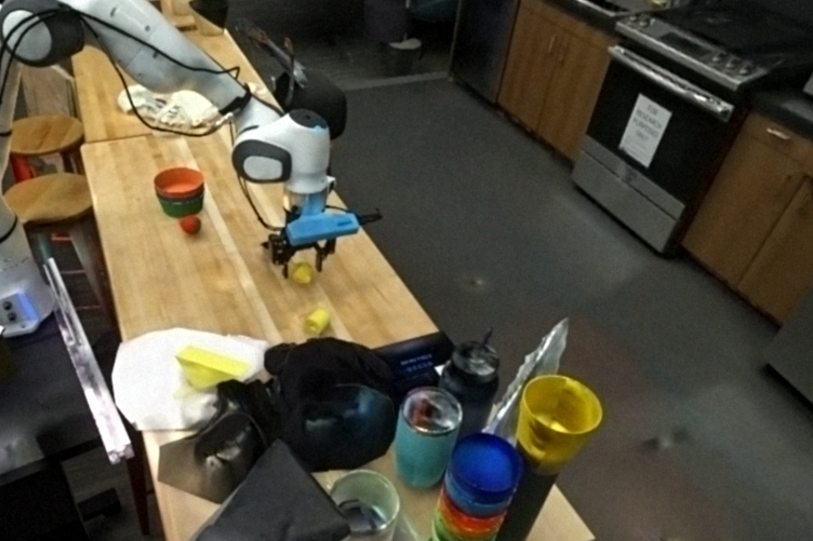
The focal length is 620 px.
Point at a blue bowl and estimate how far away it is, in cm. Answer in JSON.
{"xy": [491, 478], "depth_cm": 80.1}
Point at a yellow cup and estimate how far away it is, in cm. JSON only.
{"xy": [567, 415], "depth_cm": 76.0}
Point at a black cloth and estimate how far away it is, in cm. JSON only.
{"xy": [325, 375], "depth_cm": 104.1}
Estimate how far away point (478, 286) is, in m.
2.924
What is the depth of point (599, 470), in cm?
220.9
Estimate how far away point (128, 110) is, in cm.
191.3
